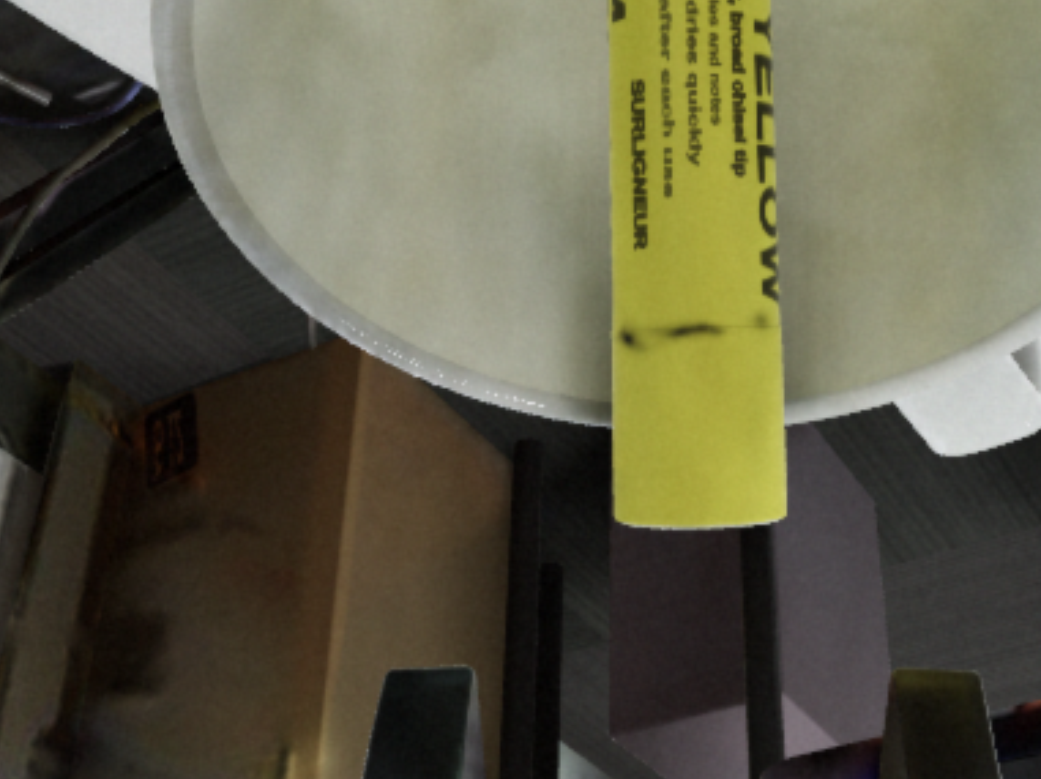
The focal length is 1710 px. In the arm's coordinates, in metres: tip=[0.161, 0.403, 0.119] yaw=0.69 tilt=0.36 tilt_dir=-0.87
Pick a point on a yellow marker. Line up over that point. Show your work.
Yellow marker: pixel (689, 394)
Where the gripper would land: (678, 312)
Offset right in the picture ≈ 0.001 m
Offset up in the picture ≈ -0.005 m
Picture right, in the arm's axes = (cos(yaw), sin(yaw)) = (cos(0.69), sin(0.69)) = (0.771, 0.637)
Picture up, in the arm's axes = (-sin(yaw), cos(yaw)) = (-0.637, 0.771)
Move = offset right × picture right + offset up × picture up = 0.001 × (0.771, 0.637) + (-0.005) × (-0.637, 0.771) = (0.004, -0.003) m
Target = tip + move = (0.161, 0.403) + (0.004, -0.003) = (0.165, 0.400) m
Length of the move = √(0.004² + (-0.003)²) = 0.005 m
Lined up to begin with (within 0.02 m)? 0.005 < 0.02, so yes
